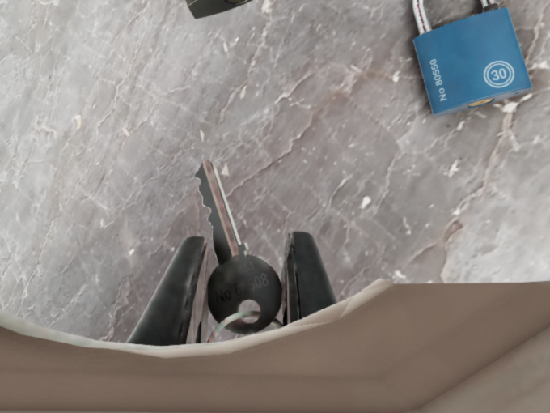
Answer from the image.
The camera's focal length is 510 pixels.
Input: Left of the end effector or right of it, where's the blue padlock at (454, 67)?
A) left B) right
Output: B) right
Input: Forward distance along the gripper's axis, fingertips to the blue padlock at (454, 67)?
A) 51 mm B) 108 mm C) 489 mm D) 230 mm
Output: B) 108 mm
